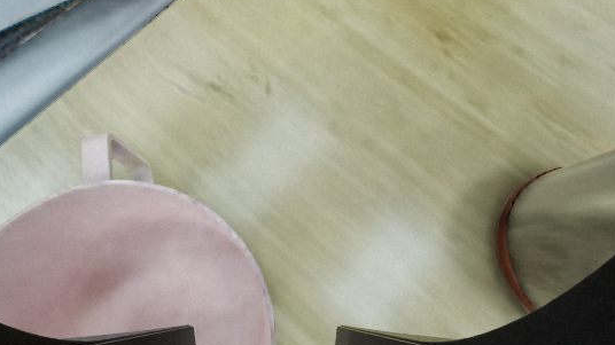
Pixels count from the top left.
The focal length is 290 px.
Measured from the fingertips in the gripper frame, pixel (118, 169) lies 10.9 centimetres left, 3.5 centimetres up and 11.9 centimetres forward.
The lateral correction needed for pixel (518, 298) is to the right.
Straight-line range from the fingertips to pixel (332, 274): 9.2 centimetres.
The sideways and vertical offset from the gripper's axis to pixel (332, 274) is 4.4 centimetres right and 2.7 centimetres down.
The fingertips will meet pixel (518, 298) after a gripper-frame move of 16.0 centimetres right, 3.5 centimetres down and 6.3 centimetres forward.
